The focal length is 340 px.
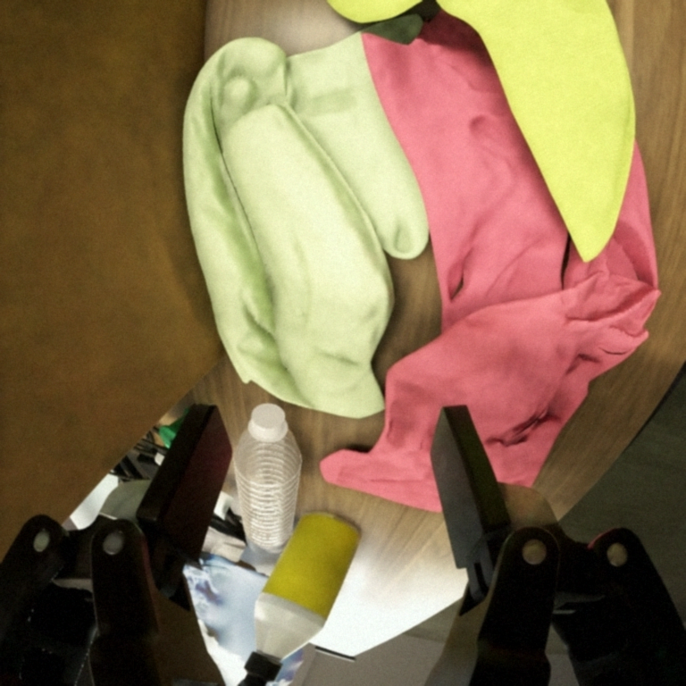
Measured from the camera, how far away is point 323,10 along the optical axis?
4.87 inches

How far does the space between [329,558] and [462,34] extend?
43.0 centimetres

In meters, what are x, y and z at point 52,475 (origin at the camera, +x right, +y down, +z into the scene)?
(-0.152, 0.069, 0.122)

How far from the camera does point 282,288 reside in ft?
0.738

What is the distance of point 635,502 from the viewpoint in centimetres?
99.7

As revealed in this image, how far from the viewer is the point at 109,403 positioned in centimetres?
16.1

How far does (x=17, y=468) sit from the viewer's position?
3.96 inches

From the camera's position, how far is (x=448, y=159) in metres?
0.124

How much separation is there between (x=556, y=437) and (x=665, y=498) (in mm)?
1632

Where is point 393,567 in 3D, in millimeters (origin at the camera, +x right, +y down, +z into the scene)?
(70, 312, 398)

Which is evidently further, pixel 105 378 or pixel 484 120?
pixel 105 378

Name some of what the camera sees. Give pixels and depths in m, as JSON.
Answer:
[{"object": "yellow cloth", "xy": [564, 85], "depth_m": 0.082}, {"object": "clear plastic water bottle", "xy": [262, 453], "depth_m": 0.253}, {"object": "yellow container", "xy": [294, 622], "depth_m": 0.244}, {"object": "pale green cloth", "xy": [314, 177], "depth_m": 0.153}]

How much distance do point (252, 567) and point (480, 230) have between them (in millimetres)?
722

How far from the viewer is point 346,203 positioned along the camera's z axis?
0.162 m

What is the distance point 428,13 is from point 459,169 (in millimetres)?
96

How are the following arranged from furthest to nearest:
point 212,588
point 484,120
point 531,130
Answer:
point 212,588 > point 484,120 > point 531,130

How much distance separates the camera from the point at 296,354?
9.89 inches

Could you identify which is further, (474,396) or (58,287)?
(474,396)
